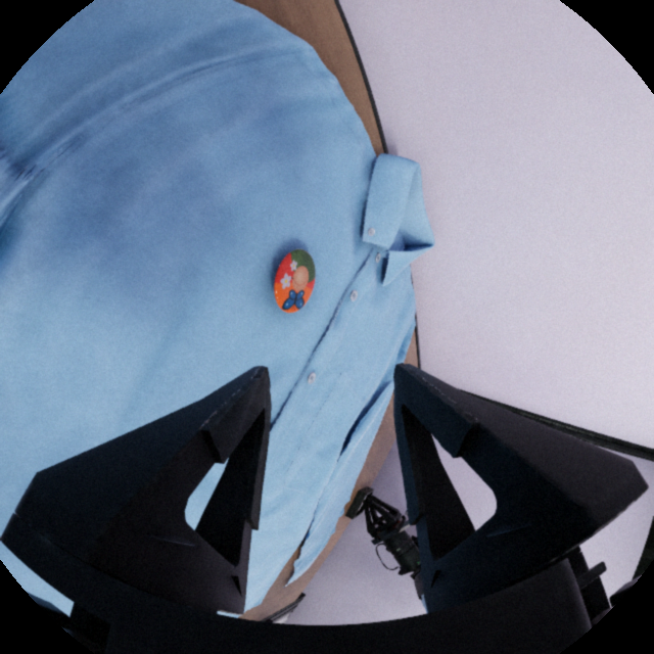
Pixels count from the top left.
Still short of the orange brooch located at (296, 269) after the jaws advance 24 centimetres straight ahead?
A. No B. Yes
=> A. No
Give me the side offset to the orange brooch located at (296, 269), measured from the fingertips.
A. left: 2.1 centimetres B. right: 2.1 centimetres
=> A. left: 2.1 centimetres
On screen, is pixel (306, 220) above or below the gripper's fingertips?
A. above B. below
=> A. above
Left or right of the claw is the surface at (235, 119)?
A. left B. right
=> A. left
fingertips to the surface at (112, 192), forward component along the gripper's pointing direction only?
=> 2.3 centimetres
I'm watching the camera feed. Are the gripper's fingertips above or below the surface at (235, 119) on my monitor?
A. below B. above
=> A. below
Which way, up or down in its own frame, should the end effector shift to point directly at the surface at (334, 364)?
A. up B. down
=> B. down
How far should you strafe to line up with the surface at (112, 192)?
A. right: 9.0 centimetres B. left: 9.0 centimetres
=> B. left: 9.0 centimetres
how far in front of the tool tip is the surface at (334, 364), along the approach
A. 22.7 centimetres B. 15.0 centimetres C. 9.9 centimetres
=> B. 15.0 centimetres
